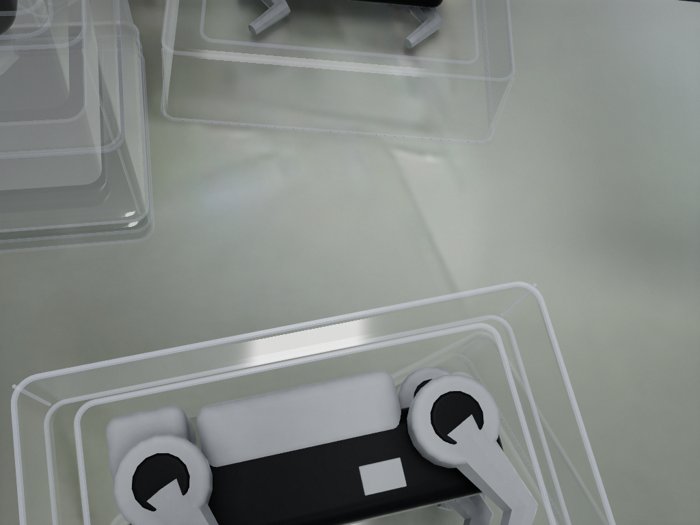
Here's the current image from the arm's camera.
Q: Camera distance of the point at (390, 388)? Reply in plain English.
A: Around 22.5cm.
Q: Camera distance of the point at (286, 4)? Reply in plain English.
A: Around 39.7cm.
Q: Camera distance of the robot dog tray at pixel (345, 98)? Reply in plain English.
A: Around 36.4cm.
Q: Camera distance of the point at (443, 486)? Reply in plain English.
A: Around 21.7cm.
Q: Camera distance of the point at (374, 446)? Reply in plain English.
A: Around 21.9cm.
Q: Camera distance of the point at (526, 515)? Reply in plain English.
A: Around 20.5cm.
